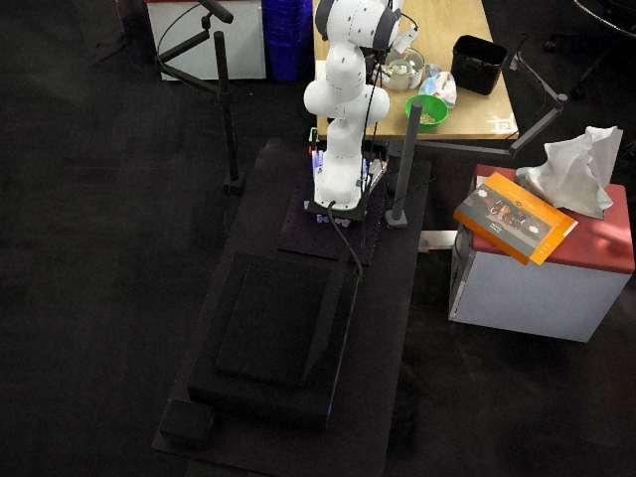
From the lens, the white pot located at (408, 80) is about 8.7 ft away.
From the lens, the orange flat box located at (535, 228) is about 8.2 ft away.
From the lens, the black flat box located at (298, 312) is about 6.5 ft away.
